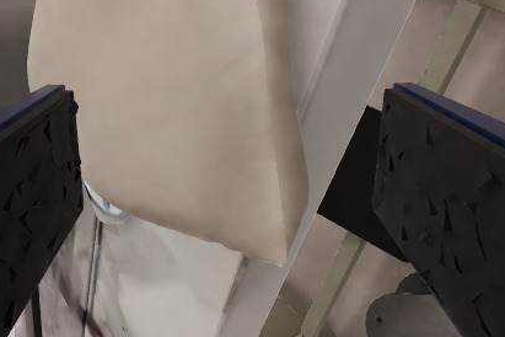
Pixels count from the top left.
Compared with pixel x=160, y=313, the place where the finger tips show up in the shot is higher.
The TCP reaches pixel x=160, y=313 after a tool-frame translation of 31 mm to the left, 140 mm down and 124 mm forward.
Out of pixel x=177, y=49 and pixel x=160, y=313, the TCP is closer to pixel x=177, y=49.
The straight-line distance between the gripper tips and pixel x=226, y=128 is 26 mm.
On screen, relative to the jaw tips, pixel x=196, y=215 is lower.
